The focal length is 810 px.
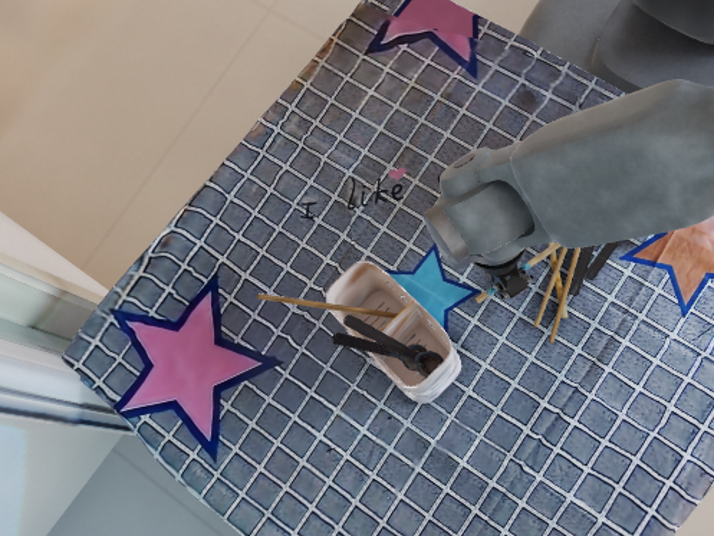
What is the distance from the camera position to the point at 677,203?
578mm

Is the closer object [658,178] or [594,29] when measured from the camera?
[658,178]

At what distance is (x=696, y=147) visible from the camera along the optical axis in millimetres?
546

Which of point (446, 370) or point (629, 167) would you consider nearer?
point (629, 167)

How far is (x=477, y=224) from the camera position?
716mm

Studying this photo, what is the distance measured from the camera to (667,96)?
566 mm

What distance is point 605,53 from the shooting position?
1342 millimetres

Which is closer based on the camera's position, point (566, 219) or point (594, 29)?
point (566, 219)

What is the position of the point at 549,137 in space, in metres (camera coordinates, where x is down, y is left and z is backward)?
(-0.104, -0.155, -0.646)

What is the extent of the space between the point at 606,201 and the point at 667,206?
4.7 centimetres

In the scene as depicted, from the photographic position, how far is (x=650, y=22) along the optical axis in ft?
4.393

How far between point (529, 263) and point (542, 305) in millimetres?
56

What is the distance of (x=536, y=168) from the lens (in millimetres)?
643

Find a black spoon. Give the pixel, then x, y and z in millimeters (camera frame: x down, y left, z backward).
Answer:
(427,367), at (126, -91, -1016)

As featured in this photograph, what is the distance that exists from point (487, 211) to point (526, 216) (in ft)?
0.122

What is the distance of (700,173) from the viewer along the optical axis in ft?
1.816

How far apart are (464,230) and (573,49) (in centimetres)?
84.2

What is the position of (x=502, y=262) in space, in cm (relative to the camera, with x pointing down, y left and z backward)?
(-0.6, -14.7, -81.1)
